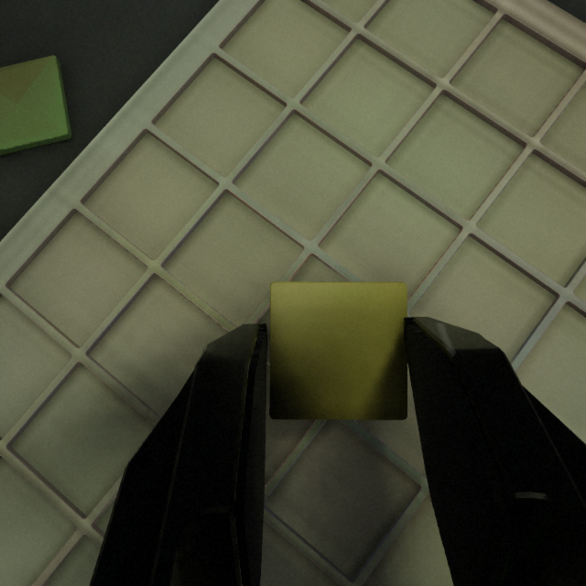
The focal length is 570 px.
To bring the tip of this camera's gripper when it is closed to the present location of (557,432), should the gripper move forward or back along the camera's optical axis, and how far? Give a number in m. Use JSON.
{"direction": "back", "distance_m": 0.038}

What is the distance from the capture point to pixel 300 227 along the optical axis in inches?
6.13

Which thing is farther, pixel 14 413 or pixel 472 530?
pixel 14 413

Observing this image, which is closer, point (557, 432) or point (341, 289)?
point (557, 432)

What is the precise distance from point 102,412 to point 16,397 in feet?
0.08

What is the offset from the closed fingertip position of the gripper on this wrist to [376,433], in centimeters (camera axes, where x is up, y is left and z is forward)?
(-2.7, -1.2, 3.2)

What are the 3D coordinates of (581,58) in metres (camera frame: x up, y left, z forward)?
(0.066, -0.081, 0.160)

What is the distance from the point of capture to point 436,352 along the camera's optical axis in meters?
0.08

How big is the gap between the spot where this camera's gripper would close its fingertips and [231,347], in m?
0.03

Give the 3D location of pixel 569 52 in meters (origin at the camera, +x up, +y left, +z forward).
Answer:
(0.068, -0.078, 0.161)

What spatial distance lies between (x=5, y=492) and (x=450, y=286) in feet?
0.41

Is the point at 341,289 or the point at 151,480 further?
the point at 341,289

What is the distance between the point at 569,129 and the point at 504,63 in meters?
0.03

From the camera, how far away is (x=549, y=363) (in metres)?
0.14

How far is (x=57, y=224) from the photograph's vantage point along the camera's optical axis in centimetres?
15.7

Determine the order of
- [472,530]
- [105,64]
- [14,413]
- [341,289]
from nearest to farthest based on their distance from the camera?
[472,530] → [341,289] → [14,413] → [105,64]

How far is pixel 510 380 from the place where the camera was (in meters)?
0.07

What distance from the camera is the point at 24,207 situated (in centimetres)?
16.4

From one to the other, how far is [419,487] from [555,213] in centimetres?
8.1

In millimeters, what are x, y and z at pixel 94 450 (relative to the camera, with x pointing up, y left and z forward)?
(-40, 51, 146)

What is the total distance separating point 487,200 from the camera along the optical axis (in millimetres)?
152

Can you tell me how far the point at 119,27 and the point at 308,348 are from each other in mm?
126

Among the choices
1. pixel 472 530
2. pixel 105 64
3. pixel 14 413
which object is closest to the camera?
pixel 472 530

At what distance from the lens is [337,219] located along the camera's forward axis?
0.15 m

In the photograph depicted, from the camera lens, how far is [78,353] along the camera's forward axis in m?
0.15

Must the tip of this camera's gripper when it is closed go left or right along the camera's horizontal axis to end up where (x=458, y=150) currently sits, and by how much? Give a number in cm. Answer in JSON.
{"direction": "right", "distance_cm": 3.7}
